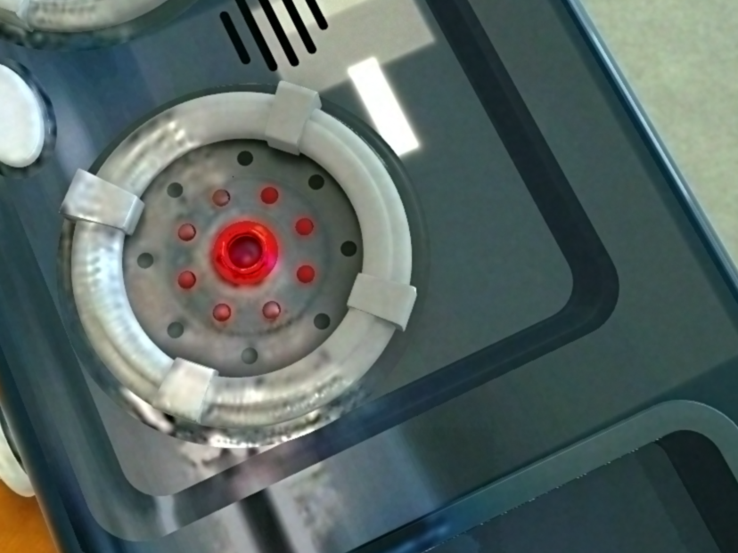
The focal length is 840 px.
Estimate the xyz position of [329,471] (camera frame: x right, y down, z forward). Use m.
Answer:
(-0.009, 0.046, 0.198)

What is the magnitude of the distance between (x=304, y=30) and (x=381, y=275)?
7.2 centimetres

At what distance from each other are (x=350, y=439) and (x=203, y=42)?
0.110 meters

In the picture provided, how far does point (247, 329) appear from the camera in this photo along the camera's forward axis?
0.205m

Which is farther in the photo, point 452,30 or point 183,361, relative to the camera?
point 452,30

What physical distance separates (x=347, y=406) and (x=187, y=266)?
5.2 cm

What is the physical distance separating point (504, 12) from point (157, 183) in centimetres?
10.0

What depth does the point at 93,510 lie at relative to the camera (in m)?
0.198

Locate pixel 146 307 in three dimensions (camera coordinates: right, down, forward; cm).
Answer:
(-5.4, 0.8, 20.8)

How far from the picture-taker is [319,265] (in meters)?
0.208

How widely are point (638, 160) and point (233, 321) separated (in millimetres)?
109

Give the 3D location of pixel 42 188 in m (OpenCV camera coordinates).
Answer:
(-0.083, -0.022, 0.217)

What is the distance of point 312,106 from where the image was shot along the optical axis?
0.209 metres

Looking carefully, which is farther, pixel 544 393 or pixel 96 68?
pixel 96 68

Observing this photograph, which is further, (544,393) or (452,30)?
(452,30)

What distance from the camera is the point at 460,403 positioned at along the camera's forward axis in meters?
0.200

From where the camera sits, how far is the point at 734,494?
0.198m

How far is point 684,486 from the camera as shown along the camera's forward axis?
0.743 ft

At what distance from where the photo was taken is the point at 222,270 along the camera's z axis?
0.677 feet

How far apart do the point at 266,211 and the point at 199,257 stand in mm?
20

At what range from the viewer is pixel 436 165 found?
21.5 centimetres
